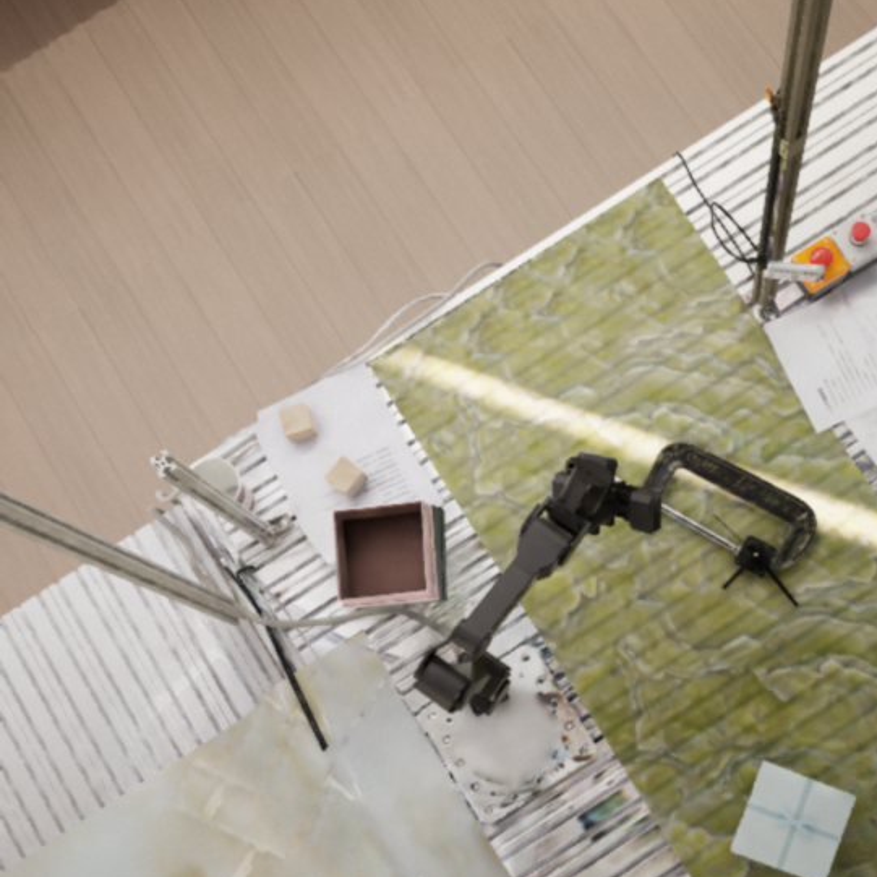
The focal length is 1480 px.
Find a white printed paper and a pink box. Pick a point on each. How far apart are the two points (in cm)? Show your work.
White printed paper: at (837, 378), depth ≈ 252.9 cm
Pink box: at (397, 532), depth ≈ 240.1 cm
Gap across the image ≈ 78.3 cm
Depth gap = 252.9 - 240.1 = 12.8 cm
Total distance = sqrt(gap across the image^2 + depth gap^2) = sqrt(78.3^2 + 12.8^2) = 79.3 cm
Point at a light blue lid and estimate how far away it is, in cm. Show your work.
Position in the image: (793, 811)
Opposite edges: (746, 805), (841, 840)
Apparent size = sqrt((841 - 746)^2 + (840 - 805)^2) = 101 px
True size ≈ 15.3 cm
Depth = focal length * true size / apparent size = 1480 * 15.3 / 101 = 224.2 cm
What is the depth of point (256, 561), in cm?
256.3
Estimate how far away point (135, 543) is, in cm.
267.9
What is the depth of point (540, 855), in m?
2.421
